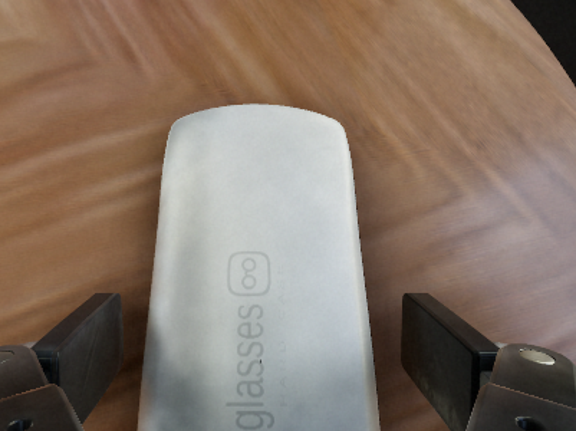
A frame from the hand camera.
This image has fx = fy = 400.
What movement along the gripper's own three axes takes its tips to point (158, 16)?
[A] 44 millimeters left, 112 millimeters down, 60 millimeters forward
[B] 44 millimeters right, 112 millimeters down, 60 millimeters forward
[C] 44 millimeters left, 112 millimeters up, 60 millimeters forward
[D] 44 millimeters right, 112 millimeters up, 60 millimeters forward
[C] 44 millimeters left, 112 millimeters up, 60 millimeters forward
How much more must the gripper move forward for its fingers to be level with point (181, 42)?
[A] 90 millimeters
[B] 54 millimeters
[B] 54 millimeters
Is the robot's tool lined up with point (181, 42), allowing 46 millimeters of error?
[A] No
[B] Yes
[A] No
